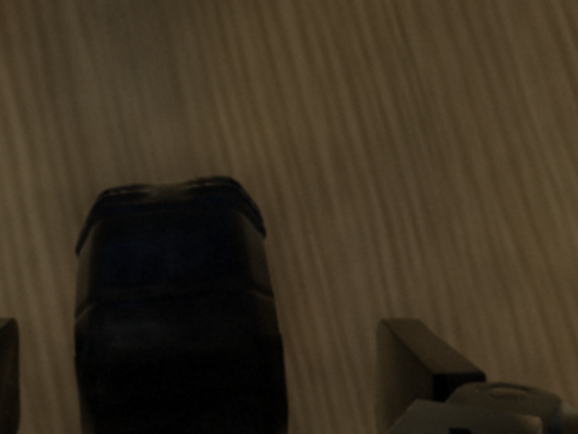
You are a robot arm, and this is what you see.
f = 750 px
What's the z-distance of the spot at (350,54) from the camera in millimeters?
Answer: Approximately 197 mm
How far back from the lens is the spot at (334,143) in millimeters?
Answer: Approximately 194 mm
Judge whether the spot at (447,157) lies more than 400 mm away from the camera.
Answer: No
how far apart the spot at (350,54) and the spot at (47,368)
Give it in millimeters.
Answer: Approximately 110 mm
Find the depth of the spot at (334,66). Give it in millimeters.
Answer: Approximately 196 mm
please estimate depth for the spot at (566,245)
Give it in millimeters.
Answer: Approximately 195 mm
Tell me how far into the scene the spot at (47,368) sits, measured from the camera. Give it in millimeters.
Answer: Approximately 181 mm
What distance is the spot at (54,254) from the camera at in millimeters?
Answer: Approximately 185 mm
